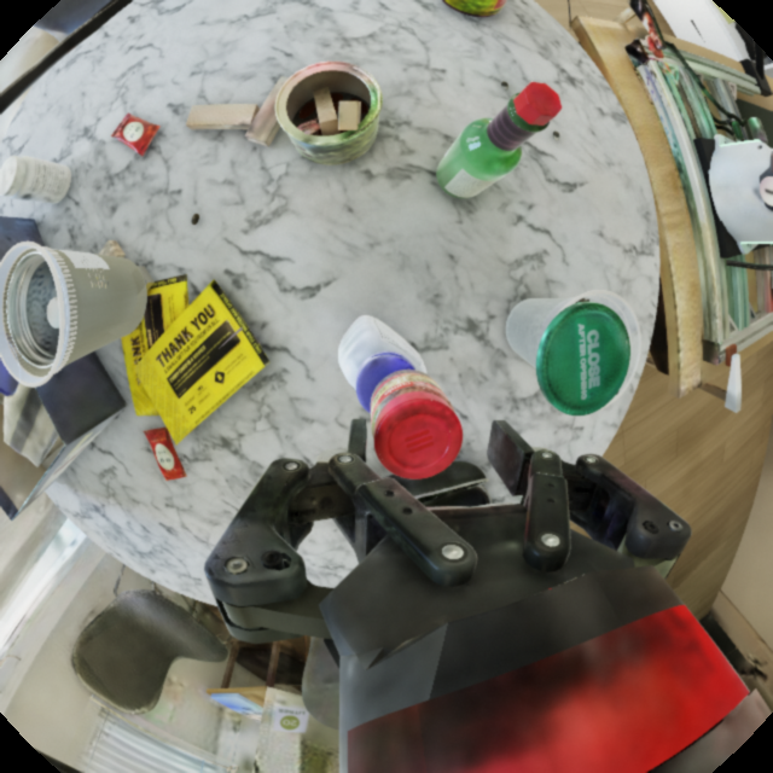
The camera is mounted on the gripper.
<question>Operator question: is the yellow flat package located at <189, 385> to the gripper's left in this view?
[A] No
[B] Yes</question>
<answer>[B]</answer>
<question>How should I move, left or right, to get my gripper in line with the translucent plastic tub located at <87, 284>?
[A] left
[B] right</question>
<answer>[A]</answer>
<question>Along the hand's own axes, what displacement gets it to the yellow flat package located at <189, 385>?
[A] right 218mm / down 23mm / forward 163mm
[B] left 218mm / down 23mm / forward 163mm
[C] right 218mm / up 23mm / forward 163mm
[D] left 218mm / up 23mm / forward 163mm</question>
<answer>[B]</answer>
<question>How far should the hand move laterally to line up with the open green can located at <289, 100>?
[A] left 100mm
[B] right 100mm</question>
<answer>[A]</answer>
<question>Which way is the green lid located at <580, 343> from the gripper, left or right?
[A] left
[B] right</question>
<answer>[B]</answer>
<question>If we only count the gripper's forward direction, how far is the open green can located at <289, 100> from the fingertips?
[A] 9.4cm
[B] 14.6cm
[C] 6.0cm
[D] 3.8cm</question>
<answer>[B]</answer>
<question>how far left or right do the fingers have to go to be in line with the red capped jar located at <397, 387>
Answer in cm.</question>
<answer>Left 1.4cm</answer>
